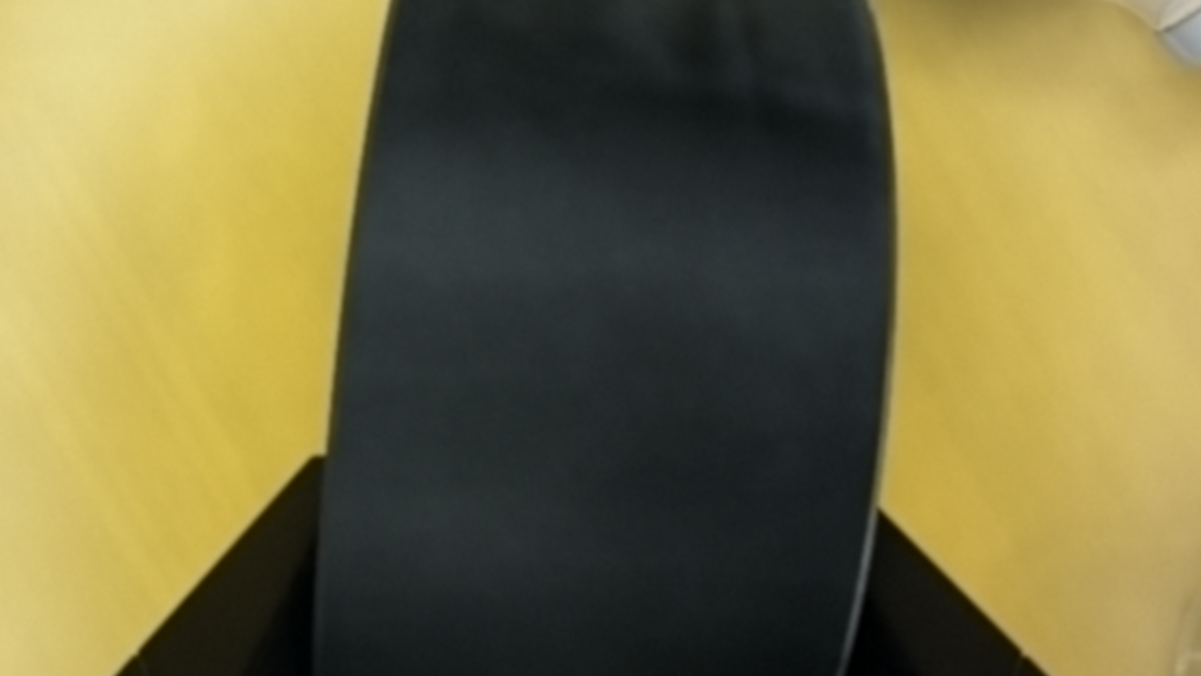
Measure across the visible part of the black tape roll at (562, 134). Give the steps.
Real size ≈ 4.9 cm
Edge pixels: (339, 329), (891, 384)
Apparent size = sqrt((891 - 339)^2 + (384 - 329)^2) = 555 px
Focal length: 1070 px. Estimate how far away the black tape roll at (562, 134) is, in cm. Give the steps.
Depth = focal length * real size / apparent size = 1070 * 4.9 / 555 = 9.4 cm
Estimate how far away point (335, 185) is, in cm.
24.9
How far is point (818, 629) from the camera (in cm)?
9.7
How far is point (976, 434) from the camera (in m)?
0.26
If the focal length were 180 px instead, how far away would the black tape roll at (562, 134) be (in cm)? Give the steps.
Depth = focal length * real size / apparent size = 180 * 4.9 / 555 = 1.6 cm
